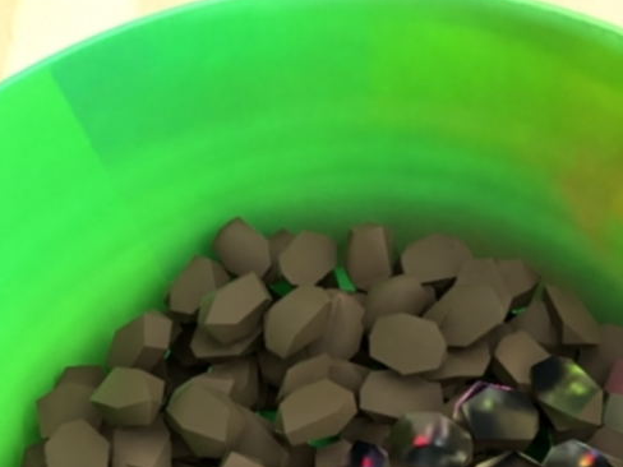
Ranking the spot at pixel 51,49 and the spot at pixel 375,111 by distance from the camera, which comes out farther?
=> the spot at pixel 51,49
Judging from the image, how far is the spot at pixel 375,111 from the spot at pixel 243,333, in metres?
=> 0.035 meters
Taking depth into account, what's the distance between the spot at pixel 217,28 and the spot at pixel 51,49, in metres?
=> 0.085 meters
Of the spot at pixel 397,213 and the spot at pixel 36,111, which lies nearer to the camera?
=> the spot at pixel 36,111
The spot at pixel 101,161 — depth, in metres?
=> 0.116 meters
Camera distance of the spot at pixel 243,333, in metres?
=> 0.116 meters
how far away is the spot at pixel 397,213 from the spot at pixel 36,111
Measure in metres.
=> 0.054 meters
Estimate the distance from the camera to the spot at pixel 217,28. Measure in metres.
=> 0.111 meters
